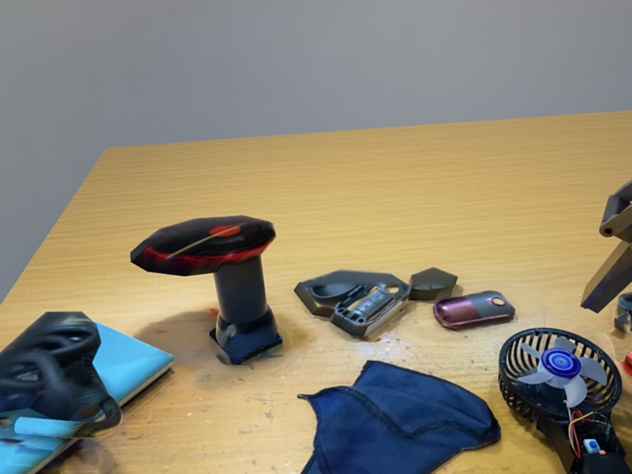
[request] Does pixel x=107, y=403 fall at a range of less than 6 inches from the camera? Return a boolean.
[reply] false
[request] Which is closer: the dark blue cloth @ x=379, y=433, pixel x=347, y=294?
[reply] the dark blue cloth @ x=379, y=433
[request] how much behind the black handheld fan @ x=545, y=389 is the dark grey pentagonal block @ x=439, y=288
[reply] approximately 4 inches
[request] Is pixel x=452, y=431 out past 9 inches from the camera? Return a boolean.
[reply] true
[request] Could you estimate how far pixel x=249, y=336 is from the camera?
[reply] approximately 17 inches
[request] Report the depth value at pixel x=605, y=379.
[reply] approximately 14 inches
